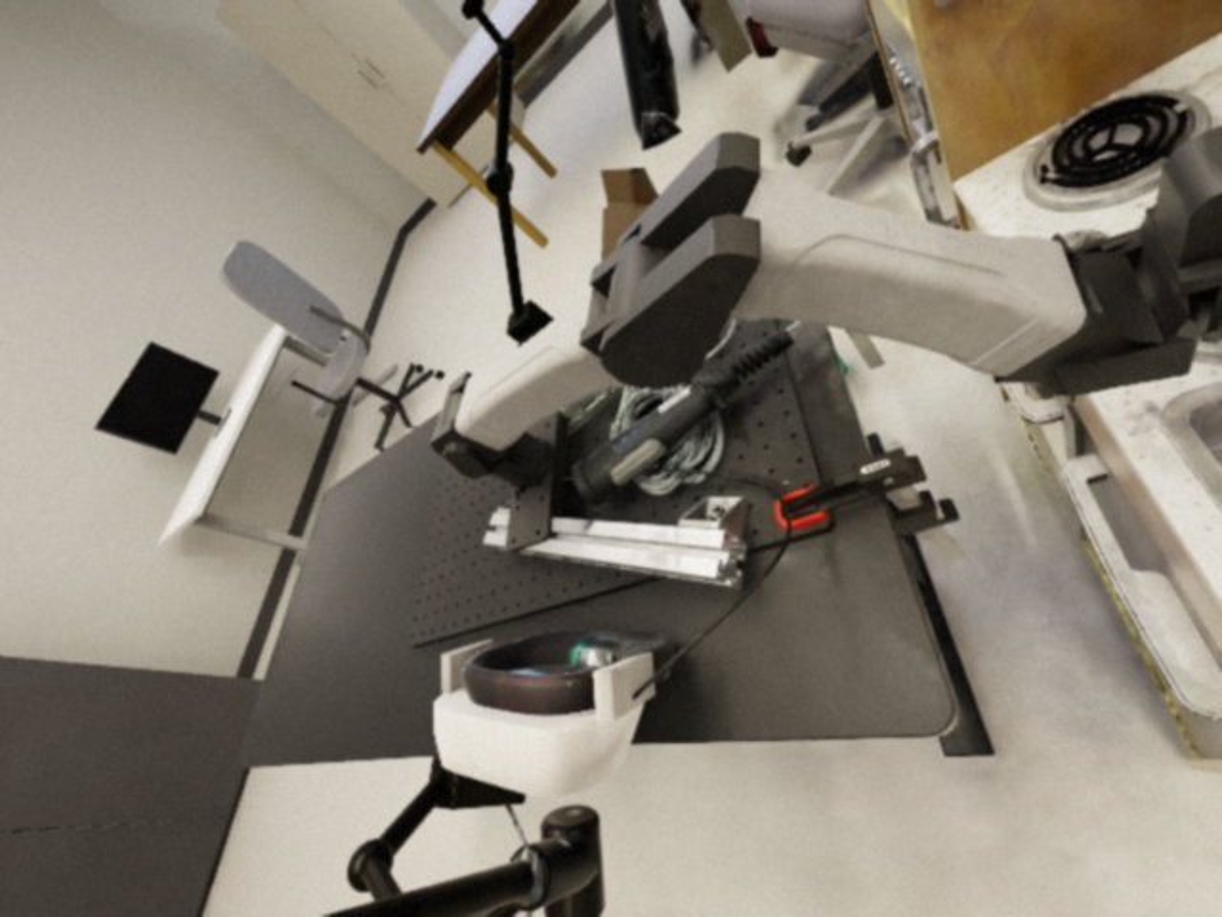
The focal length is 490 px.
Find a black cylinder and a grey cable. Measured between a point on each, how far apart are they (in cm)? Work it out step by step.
Black cylinder: at (638, 451), depth: about 48.0 cm
Grey cable: at (697, 453), depth: about 47.9 cm
Gap in the image plane: about 5.7 cm
Depth gap = 48.0 - 47.9 = 0.1 cm
Total distance = sqrt(gap in the image plane^2 + depth gap^2) = sqrt(5.7^2 + 0.1^2) = 5.7 cm
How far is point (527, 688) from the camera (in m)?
0.341
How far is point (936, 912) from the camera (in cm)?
76.0
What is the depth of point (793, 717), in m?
0.354
